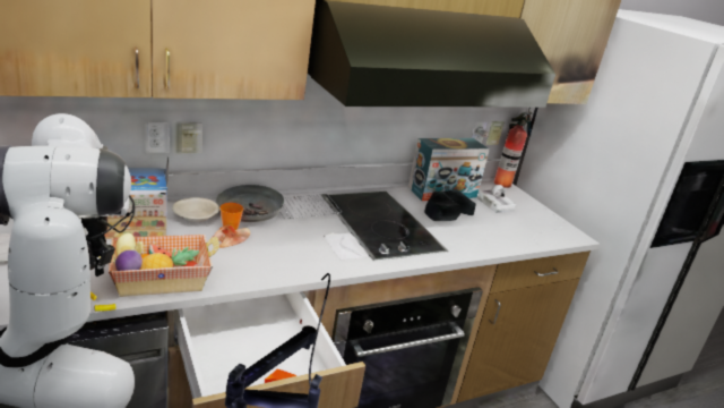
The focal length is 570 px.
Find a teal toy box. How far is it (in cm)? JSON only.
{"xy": [457, 159], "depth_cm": 241.0}
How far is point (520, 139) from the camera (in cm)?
260.1
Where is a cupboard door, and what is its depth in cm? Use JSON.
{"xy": [522, 350], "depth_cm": 250.1}
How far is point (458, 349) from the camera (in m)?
2.255
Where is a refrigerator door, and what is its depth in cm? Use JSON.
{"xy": [683, 180], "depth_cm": 211.0}
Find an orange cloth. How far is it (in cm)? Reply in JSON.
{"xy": [225, 238], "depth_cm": 190.7}
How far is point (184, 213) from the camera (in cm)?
204.0
